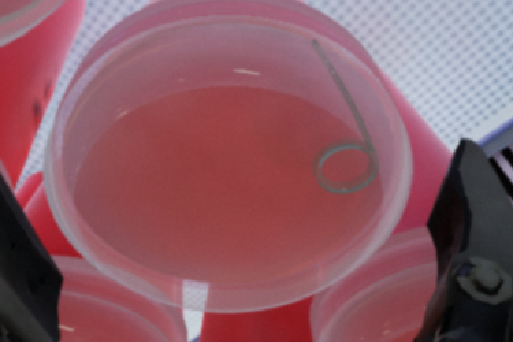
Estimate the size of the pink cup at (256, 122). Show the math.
Real span: about 8.4 cm
Edge pixels: (105, 274), (348, 31)
Span in the image = sqrt((348 - 105)^2 + (274 - 31)^2) = 344 px
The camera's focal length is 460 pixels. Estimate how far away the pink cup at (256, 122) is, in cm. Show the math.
Depth = focal length * real span / span in the image = 460 * 8.4 / 344 = 11.2 cm
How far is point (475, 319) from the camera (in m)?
0.073
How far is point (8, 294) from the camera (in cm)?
9.0
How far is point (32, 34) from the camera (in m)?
0.189
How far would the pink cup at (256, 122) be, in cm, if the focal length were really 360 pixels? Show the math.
Depth = focal length * real span / span in the image = 360 * 8.4 / 344 = 8.8 cm
